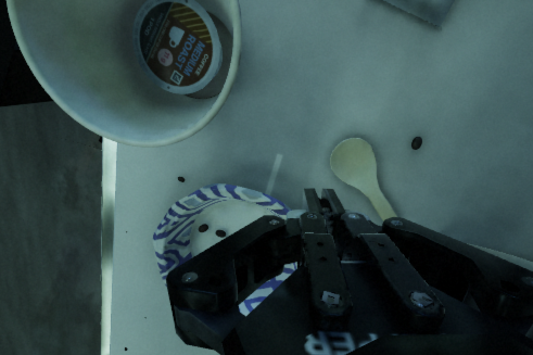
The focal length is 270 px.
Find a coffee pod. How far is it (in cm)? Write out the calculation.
Position in the image: (173, 29)
Edges: (145, 73), (207, 12)
Apparent span = sqrt((207 - 145)**2 + (73 - 12)**2) = 87 px
True span ~ 5.0 cm
Distance from the camera = focal length * true span / apparent span = 270 * 5.0 / 87 = 15.5 cm
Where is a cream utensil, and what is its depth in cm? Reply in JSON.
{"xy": [353, 161], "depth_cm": 23.6}
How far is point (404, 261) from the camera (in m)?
0.089
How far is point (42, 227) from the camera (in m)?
1.285
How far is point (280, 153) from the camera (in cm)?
23.7
